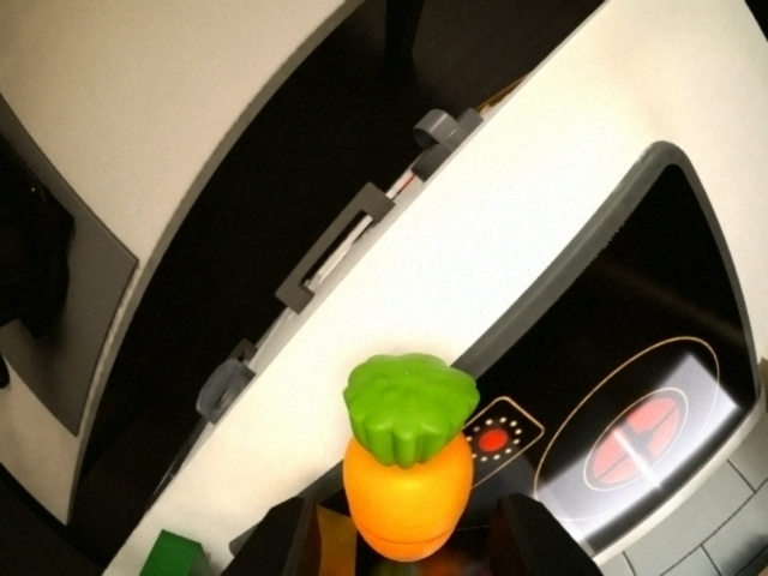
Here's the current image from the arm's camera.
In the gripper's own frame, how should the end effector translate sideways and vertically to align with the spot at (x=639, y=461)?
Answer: 0.115 metres right, then 0.022 metres down
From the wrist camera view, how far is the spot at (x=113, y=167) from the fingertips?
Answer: 0.286 metres
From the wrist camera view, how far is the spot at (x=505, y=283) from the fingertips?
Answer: 0.076 metres
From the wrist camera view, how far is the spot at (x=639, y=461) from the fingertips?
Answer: 0.123 metres
